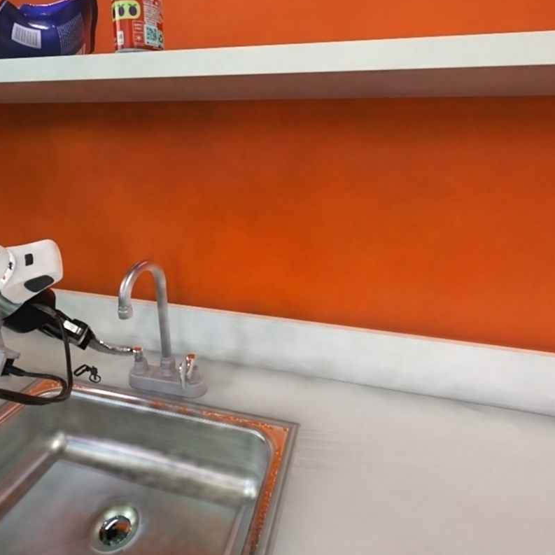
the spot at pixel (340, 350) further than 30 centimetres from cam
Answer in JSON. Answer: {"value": true}
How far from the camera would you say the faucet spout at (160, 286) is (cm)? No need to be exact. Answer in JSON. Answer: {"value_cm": 61}
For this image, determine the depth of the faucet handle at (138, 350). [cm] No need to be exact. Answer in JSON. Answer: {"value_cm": 66}
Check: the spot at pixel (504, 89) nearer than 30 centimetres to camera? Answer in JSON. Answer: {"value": false}
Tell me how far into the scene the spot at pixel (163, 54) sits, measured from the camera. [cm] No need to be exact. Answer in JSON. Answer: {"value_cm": 40}
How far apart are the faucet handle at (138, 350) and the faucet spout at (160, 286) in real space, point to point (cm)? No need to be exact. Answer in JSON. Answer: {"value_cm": 13}
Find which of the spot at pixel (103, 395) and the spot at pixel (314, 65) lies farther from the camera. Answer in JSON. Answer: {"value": "spot at pixel (103, 395)"}
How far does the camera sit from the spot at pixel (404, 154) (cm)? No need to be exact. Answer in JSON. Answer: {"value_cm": 56}
